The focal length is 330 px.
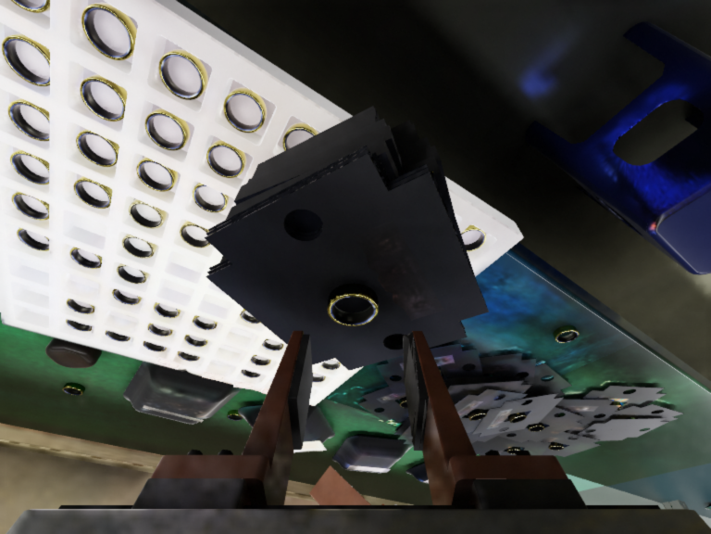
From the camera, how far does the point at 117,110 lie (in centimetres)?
19.9

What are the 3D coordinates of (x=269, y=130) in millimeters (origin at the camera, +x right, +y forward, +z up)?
(-50, 195, 80)

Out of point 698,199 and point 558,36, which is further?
point 558,36

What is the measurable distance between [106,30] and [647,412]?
0.71 metres

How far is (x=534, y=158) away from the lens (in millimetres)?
1028

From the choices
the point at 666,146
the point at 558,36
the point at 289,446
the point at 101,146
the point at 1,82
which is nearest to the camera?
the point at 289,446

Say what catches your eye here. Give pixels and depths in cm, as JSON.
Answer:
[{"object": "black box", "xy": [353, 456], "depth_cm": 56.6}]

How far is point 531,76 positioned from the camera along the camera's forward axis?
34.39 inches

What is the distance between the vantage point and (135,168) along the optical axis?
0.712 ft

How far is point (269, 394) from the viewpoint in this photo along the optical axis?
110mm

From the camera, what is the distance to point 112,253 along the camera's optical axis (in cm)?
26.0

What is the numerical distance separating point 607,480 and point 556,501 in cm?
96.1

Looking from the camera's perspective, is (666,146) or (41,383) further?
(666,146)

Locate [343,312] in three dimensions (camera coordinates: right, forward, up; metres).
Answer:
(-0.006, 0.162, -0.022)

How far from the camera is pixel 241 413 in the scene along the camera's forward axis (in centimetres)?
48.2

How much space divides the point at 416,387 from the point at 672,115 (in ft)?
4.23

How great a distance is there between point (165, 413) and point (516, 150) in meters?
1.08

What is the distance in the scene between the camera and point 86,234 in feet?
0.85
